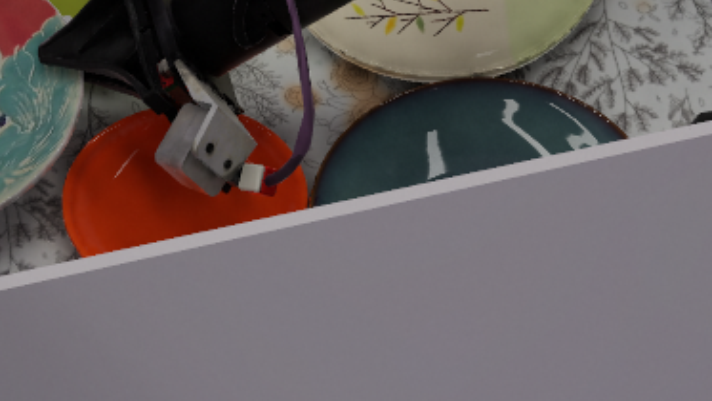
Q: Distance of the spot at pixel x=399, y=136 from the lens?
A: About 2.31 m.
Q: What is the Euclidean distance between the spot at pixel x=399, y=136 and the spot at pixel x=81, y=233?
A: About 0.21 m.
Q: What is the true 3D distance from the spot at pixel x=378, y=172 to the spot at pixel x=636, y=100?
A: About 0.18 m.
